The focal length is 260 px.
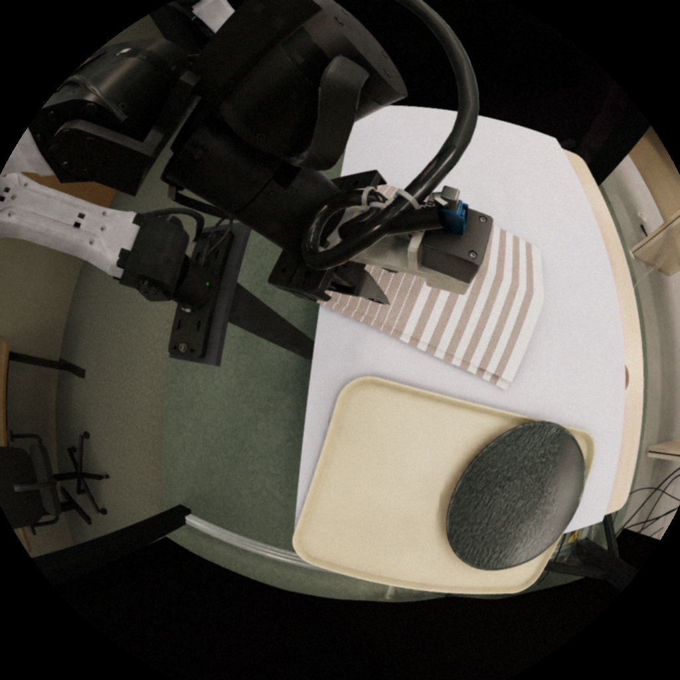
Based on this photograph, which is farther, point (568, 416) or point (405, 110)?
point (405, 110)

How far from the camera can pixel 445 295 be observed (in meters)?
0.286

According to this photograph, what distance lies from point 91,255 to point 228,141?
0.205 m

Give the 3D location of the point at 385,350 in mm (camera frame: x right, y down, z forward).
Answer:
(54, 12, 307)

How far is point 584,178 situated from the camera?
323 mm

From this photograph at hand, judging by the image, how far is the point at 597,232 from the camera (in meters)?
0.281

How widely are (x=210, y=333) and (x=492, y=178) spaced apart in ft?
1.687

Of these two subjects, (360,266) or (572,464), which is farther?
(572,464)

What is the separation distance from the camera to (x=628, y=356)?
252 millimetres

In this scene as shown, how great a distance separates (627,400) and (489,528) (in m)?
0.334

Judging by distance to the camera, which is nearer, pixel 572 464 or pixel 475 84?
pixel 475 84

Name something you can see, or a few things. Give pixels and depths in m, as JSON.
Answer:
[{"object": "black textured plate", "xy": [535, 496], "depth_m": 0.227}]

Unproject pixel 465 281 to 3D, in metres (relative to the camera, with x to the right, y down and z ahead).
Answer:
(0.064, -0.030, 0.121)

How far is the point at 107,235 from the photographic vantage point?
6.48 inches

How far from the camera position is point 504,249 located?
0.288 m

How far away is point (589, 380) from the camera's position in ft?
0.815

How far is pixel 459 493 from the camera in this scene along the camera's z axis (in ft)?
0.777

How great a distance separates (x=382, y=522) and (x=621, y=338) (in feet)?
1.526
